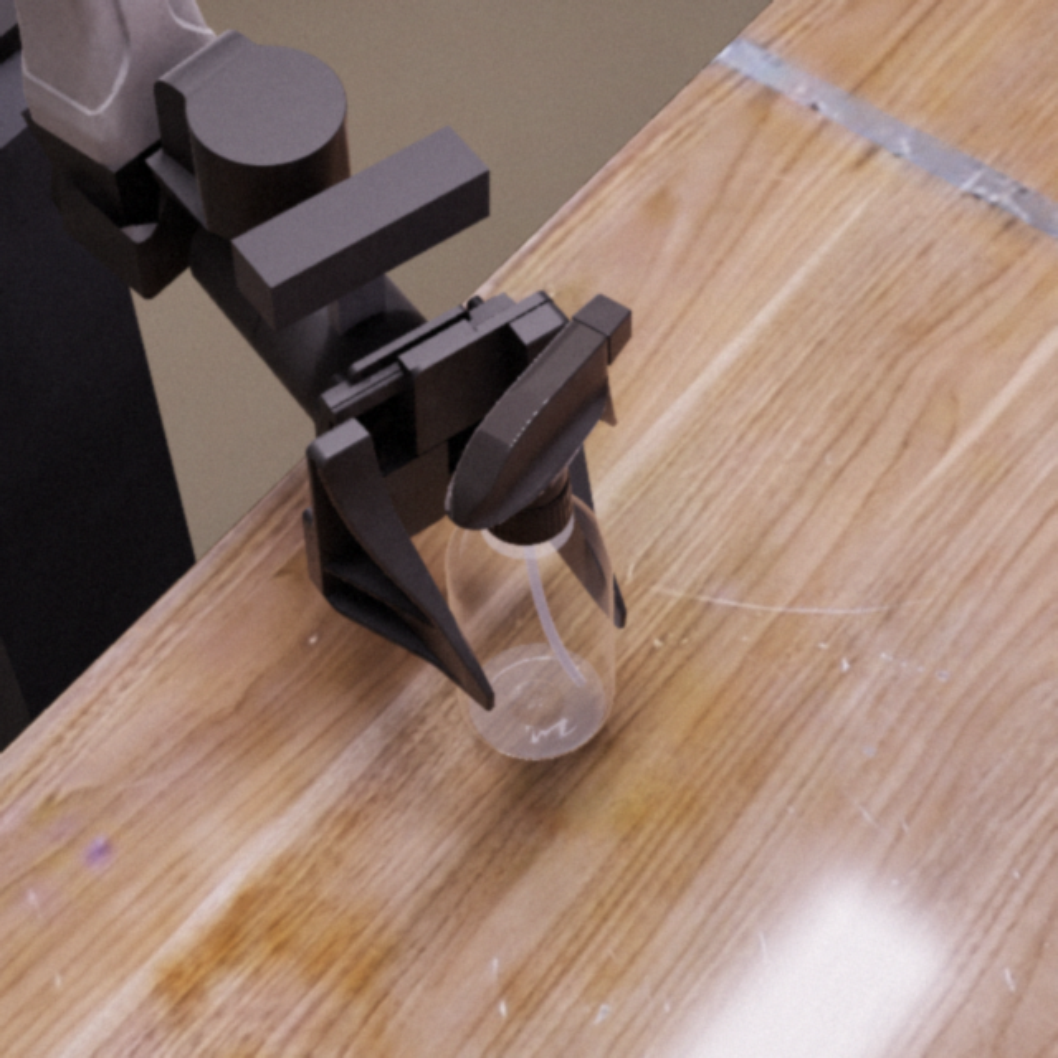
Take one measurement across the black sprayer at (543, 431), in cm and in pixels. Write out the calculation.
True size ≈ 9.0 cm
Endpoints: (493, 535), (608, 297)
Size in the image = √((608 − 493)² + (535 − 297)²) = 264 px
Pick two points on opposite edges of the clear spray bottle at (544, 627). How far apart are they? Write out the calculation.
True size ≈ 5.5 cm
Endpoints: (463, 636), (613, 621)
Size in the image = √((613 − 463)² + (636 − 621)²) = 151 px
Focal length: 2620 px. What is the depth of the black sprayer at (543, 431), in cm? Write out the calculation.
Depth = focal length × true size ÷ size in the image = 2620 × 9.0 ÷ 264 = 89.3 cm
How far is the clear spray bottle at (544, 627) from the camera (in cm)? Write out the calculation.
Depth = focal length × true size ÷ size in the image = 2620 × 5.5 ÷ 151 = 95.4 cm
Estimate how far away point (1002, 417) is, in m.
1.10
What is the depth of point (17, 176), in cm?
123.1
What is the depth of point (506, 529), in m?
0.90
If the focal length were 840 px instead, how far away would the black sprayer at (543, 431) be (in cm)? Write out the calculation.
Depth = focal length × true size ÷ size in the image = 840 × 9.0 ÷ 264 = 28.6 cm
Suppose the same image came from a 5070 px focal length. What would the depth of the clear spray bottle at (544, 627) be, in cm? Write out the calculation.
Depth = focal length × true size ÷ size in the image = 5070 × 5.5 ÷ 151 = 184.7 cm
